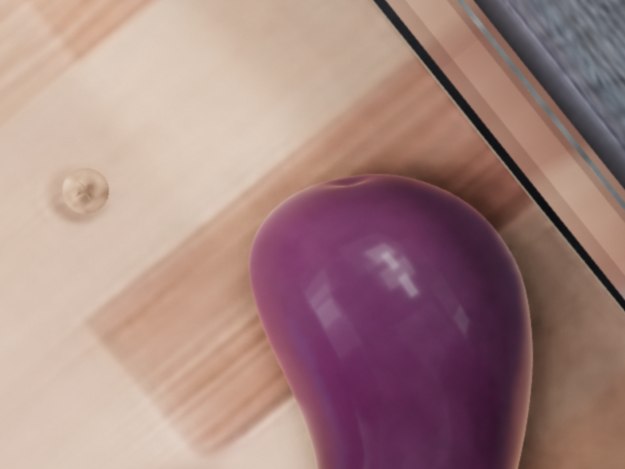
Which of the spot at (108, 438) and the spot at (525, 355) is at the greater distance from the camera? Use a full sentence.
Of the spot at (108, 438) and the spot at (525, 355), the one sitting further away is the spot at (108, 438).

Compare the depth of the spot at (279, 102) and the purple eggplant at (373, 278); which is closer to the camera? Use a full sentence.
In the comparison between the spot at (279, 102) and the purple eggplant at (373, 278), the closer to the camera is the purple eggplant at (373, 278).

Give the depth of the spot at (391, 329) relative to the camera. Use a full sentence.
The distance between the camera and the spot at (391, 329) comes out to 9.0 cm.

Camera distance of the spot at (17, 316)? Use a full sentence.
The depth of the spot at (17, 316) is 11.9 cm.

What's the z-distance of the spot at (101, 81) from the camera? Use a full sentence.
From the look of it, the spot at (101, 81) is 11.5 cm from the camera.

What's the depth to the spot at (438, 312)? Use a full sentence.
From where the picture was taken, the spot at (438, 312) is about 9.0 cm away.

